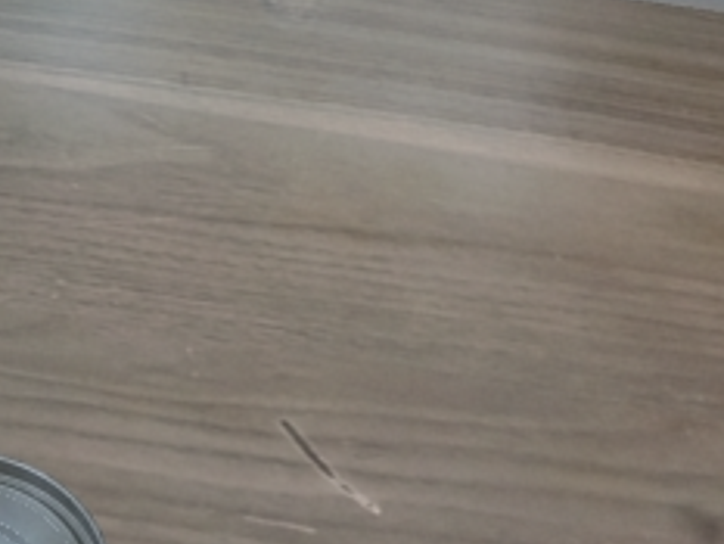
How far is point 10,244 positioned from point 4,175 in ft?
0.084

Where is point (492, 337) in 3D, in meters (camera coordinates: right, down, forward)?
(0.037, 0.018, 0.466)

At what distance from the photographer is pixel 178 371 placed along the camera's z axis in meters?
0.460

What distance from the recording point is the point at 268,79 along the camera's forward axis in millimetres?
525

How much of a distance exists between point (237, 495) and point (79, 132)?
0.442ft

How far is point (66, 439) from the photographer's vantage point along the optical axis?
1.466 feet

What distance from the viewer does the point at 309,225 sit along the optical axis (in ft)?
1.608

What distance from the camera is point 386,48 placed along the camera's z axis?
1.749 feet

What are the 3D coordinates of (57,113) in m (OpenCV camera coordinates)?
(-0.091, -0.047, 0.516)

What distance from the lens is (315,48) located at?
1.748 feet

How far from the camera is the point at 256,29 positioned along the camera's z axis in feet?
1.763

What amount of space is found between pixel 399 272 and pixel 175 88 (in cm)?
9.7

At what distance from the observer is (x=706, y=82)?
1.723ft

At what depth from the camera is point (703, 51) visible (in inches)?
21.00

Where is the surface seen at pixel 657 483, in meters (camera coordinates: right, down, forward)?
(0.079, 0.056, 0.437)

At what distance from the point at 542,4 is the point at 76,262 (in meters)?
0.175
